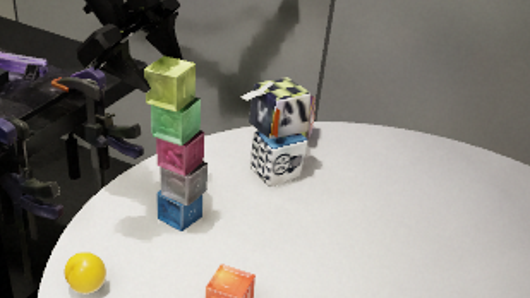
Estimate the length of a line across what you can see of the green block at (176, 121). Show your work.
True size ≈ 7.4 cm
Opposite edges: (151, 121), (200, 121)
Size in the image = 200 − 151 = 49 px
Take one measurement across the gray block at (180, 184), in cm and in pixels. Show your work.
True size ≈ 7.3 cm
Opposite edges: (161, 187), (207, 181)
Size in the image = √((207 − 161)² + (187 − 181)²) = 46 px
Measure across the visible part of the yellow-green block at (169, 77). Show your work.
True size ≈ 7.6 cm
Opposite edges: (169, 58), (169, 109)
Size in the image = 109 − 58 = 51 px
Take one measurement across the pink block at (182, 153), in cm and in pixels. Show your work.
True size ≈ 7.4 cm
Opposite edges: (156, 153), (203, 153)
Size in the image = 203 − 156 = 47 px
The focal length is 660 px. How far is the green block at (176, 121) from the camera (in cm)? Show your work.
Depth = focal length × true size ÷ size in the image = 660 × 7.4 ÷ 49 = 99.7 cm
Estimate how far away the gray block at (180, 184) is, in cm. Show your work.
Depth = focal length × true size ÷ size in the image = 660 × 7.3 ÷ 46 = 104.7 cm
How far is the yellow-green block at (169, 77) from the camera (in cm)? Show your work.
Depth = focal length × true size ÷ size in the image = 660 × 7.6 ÷ 51 = 98.4 cm
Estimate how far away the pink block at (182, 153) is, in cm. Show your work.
Depth = focal length × true size ÷ size in the image = 660 × 7.4 ÷ 47 = 103.9 cm
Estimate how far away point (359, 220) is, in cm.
110.7
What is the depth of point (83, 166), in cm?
254.7
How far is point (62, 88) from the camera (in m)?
1.22
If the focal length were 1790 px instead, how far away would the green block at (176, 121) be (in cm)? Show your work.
Depth = focal length × true size ÷ size in the image = 1790 × 7.4 ÷ 49 = 270.3 cm
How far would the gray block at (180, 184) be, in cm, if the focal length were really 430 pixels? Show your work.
Depth = focal length × true size ÷ size in the image = 430 × 7.3 ÷ 46 = 68.2 cm
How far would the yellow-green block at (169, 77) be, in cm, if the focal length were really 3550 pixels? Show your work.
Depth = focal length × true size ÷ size in the image = 3550 × 7.6 ÷ 51 = 529.0 cm
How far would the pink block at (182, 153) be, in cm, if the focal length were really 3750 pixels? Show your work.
Depth = focal length × true size ÷ size in the image = 3750 × 7.4 ÷ 47 = 590.4 cm
